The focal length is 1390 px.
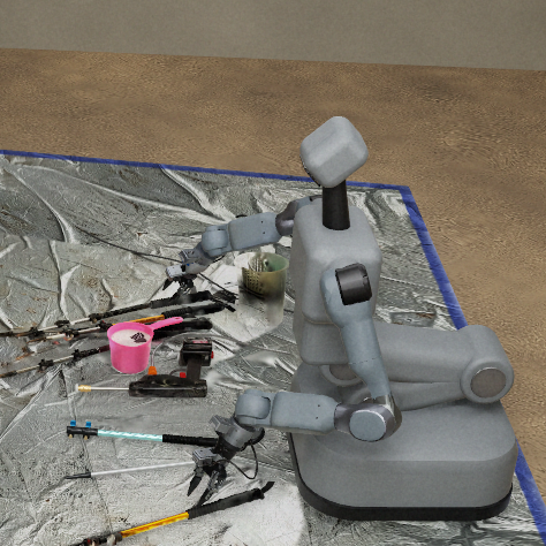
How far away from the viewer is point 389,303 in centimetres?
493.5

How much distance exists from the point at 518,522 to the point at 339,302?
3.034ft

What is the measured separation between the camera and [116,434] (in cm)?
402.6

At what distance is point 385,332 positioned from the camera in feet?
12.467

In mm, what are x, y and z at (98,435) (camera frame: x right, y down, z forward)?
(-511, 477, 4054)

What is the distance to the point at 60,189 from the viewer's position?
553.4 cm

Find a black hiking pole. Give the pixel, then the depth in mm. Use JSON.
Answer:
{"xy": [188, 298], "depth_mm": 4776}

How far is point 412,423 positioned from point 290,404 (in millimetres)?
412

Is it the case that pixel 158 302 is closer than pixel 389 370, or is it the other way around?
pixel 389 370

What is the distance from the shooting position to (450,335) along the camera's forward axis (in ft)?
12.683

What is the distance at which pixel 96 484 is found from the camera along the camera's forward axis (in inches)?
151.43

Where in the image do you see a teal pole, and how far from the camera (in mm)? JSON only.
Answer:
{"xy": [85, 433], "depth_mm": 4021}

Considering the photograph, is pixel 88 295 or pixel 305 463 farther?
pixel 88 295

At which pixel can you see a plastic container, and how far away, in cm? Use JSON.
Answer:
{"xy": [262, 277], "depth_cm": 458.7}

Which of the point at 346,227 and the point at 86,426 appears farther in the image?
the point at 86,426

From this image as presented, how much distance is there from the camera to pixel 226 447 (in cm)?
363.2

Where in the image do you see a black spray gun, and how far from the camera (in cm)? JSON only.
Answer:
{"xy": [187, 386], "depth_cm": 425.8}

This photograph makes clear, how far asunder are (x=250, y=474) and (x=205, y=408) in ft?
1.156

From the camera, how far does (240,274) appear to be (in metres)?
4.627

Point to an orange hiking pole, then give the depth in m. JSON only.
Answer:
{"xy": [110, 541], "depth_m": 3.600}

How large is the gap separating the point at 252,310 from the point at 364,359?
125.1 centimetres

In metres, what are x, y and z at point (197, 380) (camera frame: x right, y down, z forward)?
(-0.234, 0.333, 4.290)
